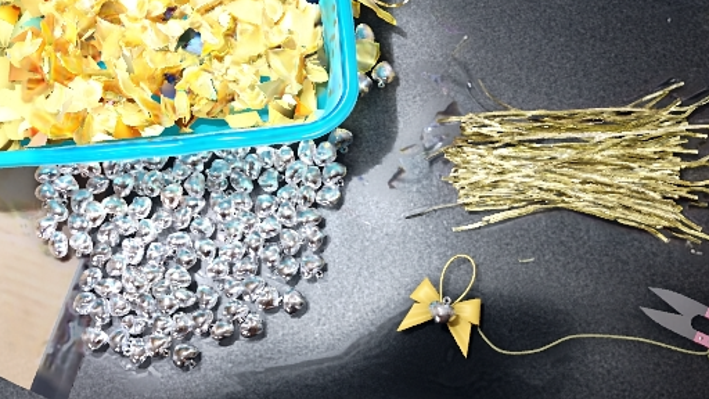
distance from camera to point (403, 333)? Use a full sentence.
The estimated depth of point (403, 333) from the camera is 750mm.

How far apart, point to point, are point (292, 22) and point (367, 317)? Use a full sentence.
The distance from point (292, 22) to point (367, 317) is 208mm.

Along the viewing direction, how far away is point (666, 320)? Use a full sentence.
Measured from the camera, point (666, 320) is 726mm away.

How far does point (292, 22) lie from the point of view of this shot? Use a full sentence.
The distance between the lens and point (292, 22) is 789mm.

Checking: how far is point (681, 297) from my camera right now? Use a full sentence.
Along the camera's viewing axis, point (681, 297) is 730mm out.

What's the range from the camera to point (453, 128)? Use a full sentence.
In camera coordinates, point (453, 128) has a depth of 781mm.

